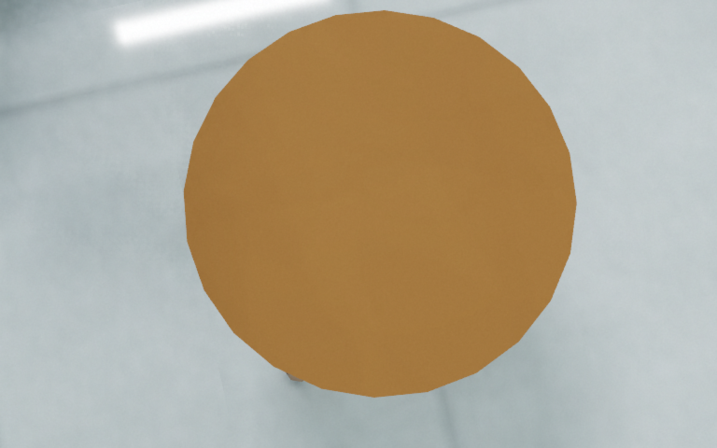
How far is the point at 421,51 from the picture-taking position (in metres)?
0.641

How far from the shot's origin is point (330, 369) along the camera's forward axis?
0.605 m

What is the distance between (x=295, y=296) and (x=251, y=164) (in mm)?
107

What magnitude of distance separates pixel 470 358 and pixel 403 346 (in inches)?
1.96

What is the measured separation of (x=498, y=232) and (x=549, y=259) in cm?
4.3

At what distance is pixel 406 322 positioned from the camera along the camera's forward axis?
61.0 cm

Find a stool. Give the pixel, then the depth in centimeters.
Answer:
(390, 158), 62.9 centimeters

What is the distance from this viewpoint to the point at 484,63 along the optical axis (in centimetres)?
64.0

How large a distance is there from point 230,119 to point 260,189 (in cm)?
6.0

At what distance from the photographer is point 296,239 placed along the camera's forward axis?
0.620 m

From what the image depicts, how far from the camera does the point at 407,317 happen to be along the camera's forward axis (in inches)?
24.04

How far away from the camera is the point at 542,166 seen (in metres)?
0.627

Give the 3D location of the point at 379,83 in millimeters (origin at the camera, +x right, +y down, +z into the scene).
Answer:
(16, -109, 638)

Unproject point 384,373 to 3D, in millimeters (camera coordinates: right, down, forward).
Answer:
(19, 111, 605)

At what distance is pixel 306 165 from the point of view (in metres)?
0.628
